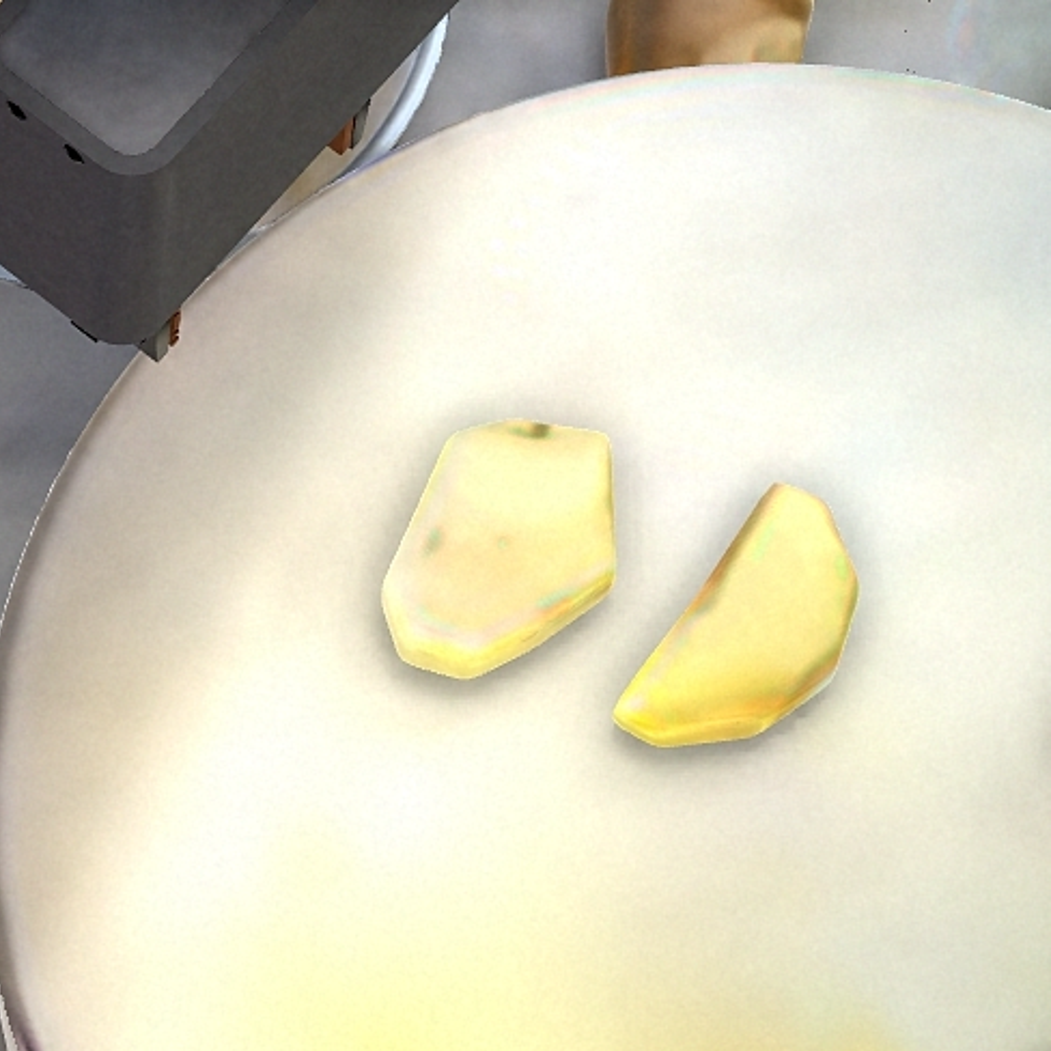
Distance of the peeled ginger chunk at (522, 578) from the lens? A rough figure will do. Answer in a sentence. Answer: The distance from the camera to the peeled ginger chunk at (522, 578) is 47 in.
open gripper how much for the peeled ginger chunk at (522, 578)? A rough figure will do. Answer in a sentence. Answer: The estimated width of the peeled ginger chunk at (522, 578) is 2 in.
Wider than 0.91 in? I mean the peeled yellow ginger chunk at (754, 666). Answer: Yes
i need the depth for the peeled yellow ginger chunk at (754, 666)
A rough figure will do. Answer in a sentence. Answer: Seen from the camera, the peeled yellow ginger chunk at (754, 666) lies at a depth of 46 in.
